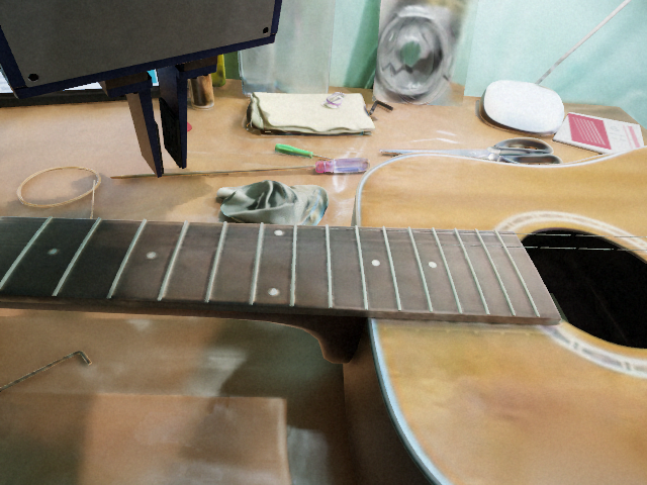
what depth is the long purple handled screwdriver at (352,165) at
(a) 645 mm
(b) 414 mm
b
please estimate depth for the small green screwdriver at (293,150)
(a) 435 mm
(b) 894 mm
a
Which one's further back, pixel (629,365) or pixel (629,166)?
(a) pixel (629,166)
(b) pixel (629,365)
a
Next: pixel (269,124) or pixel (17,293), which is closer to the camera?
(a) pixel (17,293)
(b) pixel (269,124)
a
Depth estimate for pixel (542,404), please.
(a) 52 mm
(b) 89 mm
(c) 30 mm
(d) 152 mm
d
Report the depth value at pixel (344,309).
(a) 86 mm
(b) 171 mm
(c) 22 mm
(d) 43 mm
b
